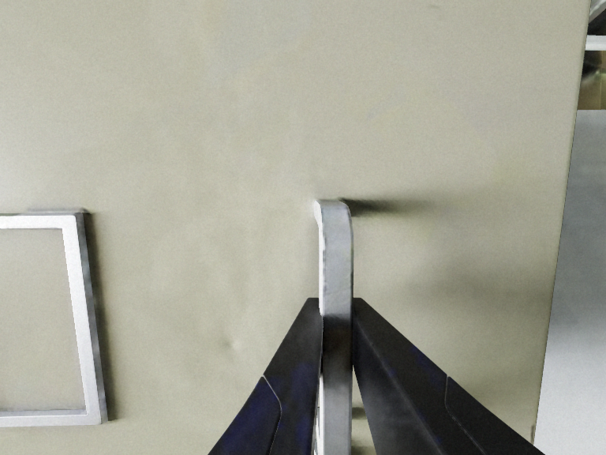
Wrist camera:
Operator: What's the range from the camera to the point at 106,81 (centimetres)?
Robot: That's 9.1 cm.
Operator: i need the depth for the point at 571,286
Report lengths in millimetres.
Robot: Depth: 429 mm.
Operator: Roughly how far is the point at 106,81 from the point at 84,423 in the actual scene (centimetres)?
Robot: It's about 13.2 cm.
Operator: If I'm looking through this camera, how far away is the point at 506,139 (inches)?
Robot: That's 3.8 in.
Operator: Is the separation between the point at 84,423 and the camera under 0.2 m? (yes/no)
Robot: Yes
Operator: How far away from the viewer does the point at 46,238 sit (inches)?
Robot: The depth is 3.9 in.
